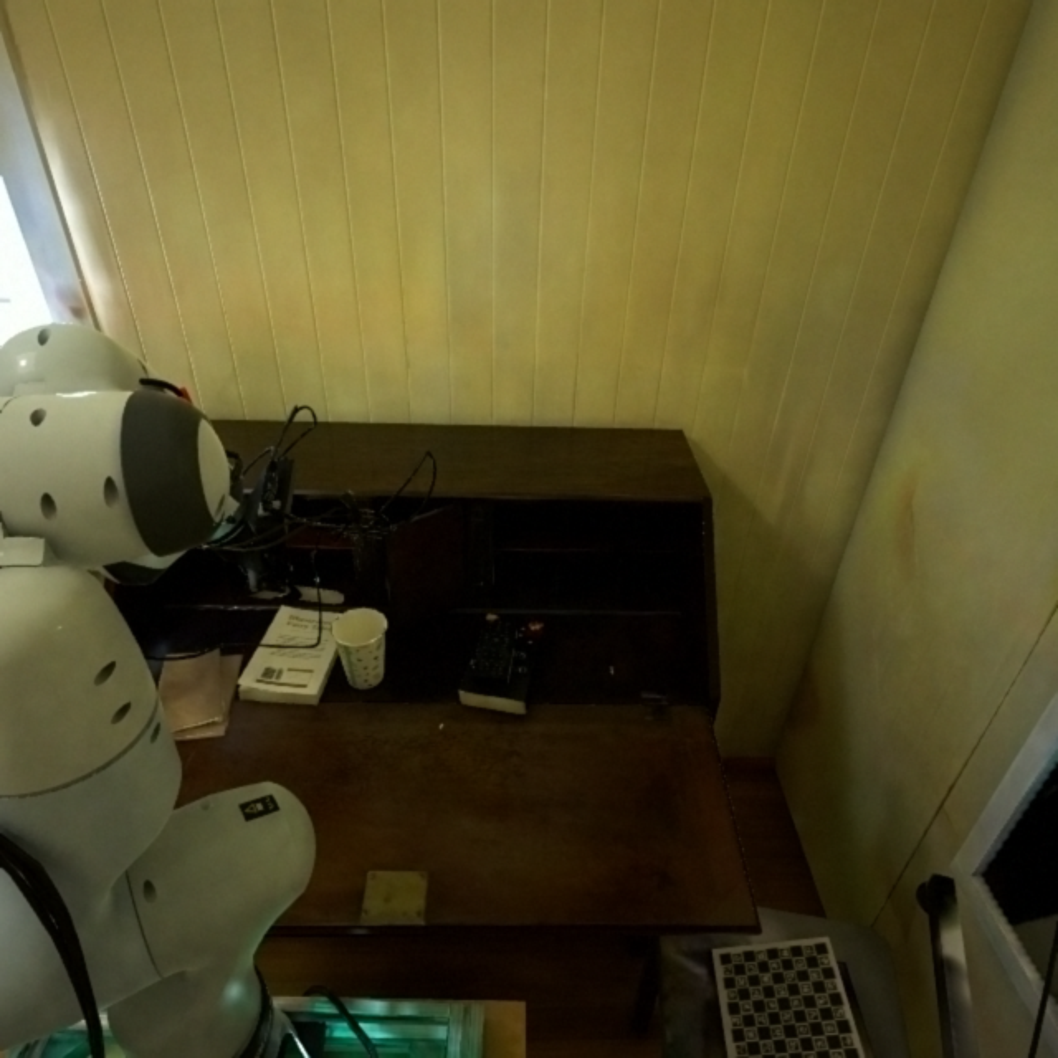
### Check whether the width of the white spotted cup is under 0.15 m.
yes

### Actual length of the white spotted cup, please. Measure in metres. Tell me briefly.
close to 0.128 m

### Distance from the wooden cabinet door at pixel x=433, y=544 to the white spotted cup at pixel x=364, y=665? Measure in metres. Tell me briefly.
Just about 0.235 m.

